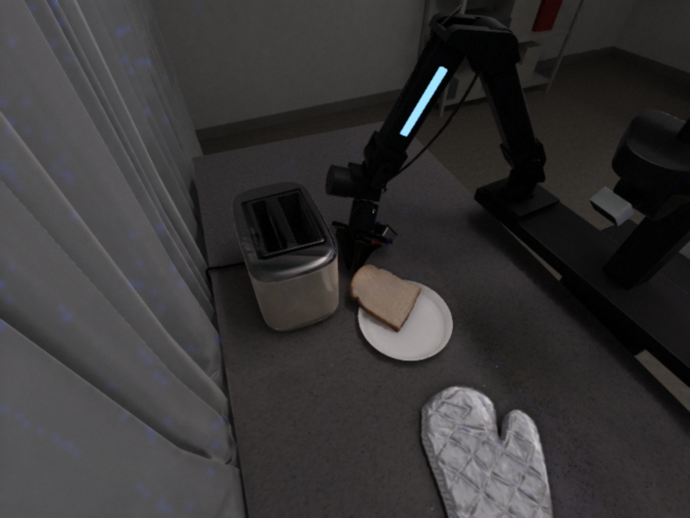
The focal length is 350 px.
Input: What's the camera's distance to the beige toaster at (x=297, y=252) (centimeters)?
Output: about 59.7 centimetres
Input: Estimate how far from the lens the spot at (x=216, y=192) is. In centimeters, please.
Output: about 100.7 centimetres
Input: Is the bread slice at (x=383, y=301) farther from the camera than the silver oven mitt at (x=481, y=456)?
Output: yes
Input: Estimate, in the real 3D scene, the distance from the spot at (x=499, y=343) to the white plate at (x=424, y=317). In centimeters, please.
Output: about 15.0 centimetres
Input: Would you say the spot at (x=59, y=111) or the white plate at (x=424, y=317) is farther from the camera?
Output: the white plate at (x=424, y=317)
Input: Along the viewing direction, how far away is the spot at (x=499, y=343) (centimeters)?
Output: about 68.3 centimetres
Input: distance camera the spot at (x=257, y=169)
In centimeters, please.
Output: about 108.1 centimetres
